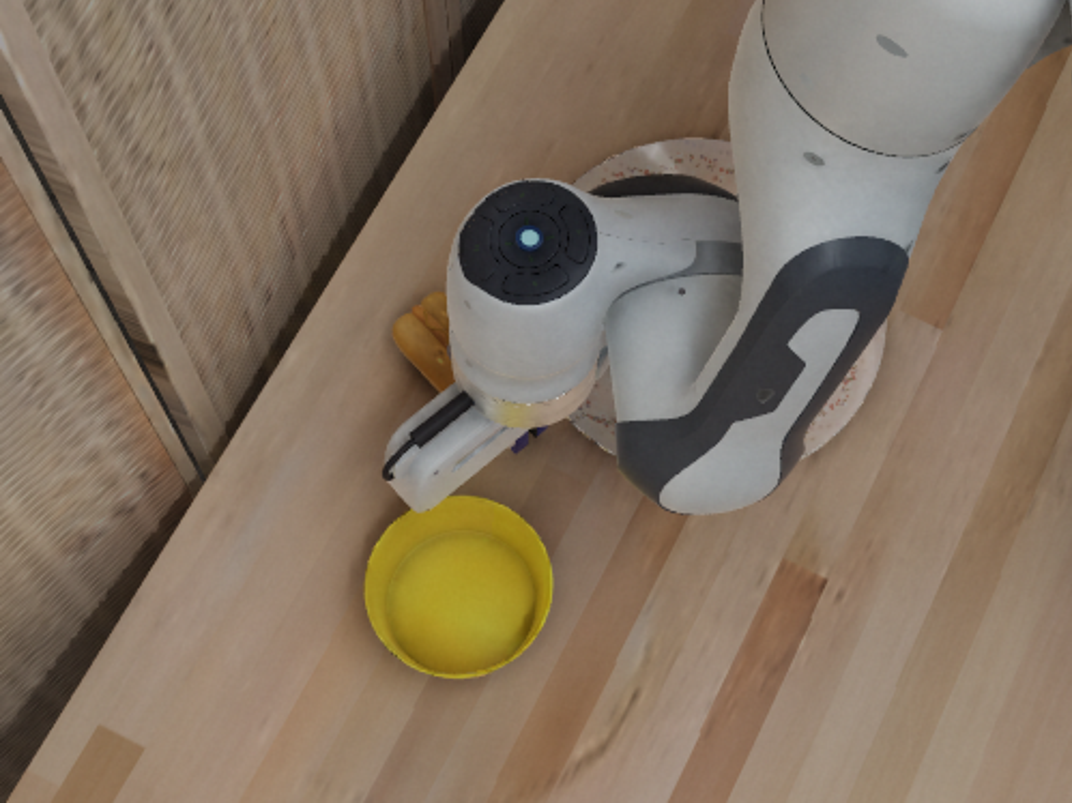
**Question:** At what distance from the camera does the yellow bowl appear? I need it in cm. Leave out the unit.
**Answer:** 116.4

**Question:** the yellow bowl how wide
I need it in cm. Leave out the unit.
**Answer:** 11.7

